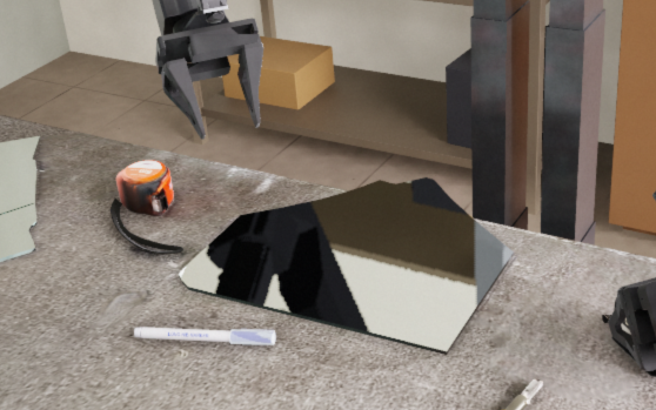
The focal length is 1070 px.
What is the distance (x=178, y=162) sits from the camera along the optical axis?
4.302 ft

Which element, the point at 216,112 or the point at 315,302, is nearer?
the point at 315,302

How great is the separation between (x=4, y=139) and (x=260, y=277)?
520 millimetres

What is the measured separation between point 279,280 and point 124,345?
0.168 m

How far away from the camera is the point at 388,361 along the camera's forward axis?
37.30 inches

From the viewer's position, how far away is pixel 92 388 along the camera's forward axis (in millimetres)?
946

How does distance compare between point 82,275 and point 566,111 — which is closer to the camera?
point 82,275

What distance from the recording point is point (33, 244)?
1160 mm

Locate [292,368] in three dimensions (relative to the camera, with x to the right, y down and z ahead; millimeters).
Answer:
(-32, 146, 949)

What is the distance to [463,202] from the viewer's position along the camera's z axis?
2.663 meters

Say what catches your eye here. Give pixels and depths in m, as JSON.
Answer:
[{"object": "mirror", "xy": [439, 264], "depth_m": 1.066}, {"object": "orange tape measure", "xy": [147, 190], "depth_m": 1.180}, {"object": "marker cap", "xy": [263, 338], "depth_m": 0.973}]

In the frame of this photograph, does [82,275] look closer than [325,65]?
Yes

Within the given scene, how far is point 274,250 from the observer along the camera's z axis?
111.2cm

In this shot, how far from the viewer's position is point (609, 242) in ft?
8.064

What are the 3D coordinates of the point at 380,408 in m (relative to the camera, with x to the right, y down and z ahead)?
(0.044, 0.171, 0.894)

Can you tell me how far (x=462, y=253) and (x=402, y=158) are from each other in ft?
5.974

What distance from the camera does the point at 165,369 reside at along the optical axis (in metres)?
0.961

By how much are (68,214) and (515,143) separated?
56.4cm
